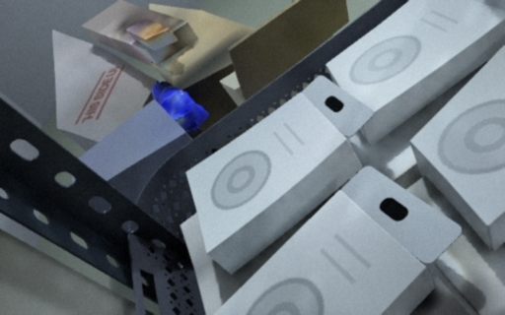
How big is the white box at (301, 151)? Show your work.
True span ≈ 13.4 cm
Edge pixels: (201, 229), (363, 104)
Span in pixels = √((363 - 201)² + (229 - 104)²) = 205 px
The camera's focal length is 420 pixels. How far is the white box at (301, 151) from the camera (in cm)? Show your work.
Distance from the camera = focal length × true span / span in pixels = 420 × 13.4 / 205 = 27.5 cm
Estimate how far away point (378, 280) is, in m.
0.201
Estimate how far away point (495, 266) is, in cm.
20.3
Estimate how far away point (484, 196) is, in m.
0.202
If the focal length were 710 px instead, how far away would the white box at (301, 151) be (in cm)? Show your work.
Distance from the camera = focal length × true span / span in pixels = 710 × 13.4 / 205 = 46.4 cm
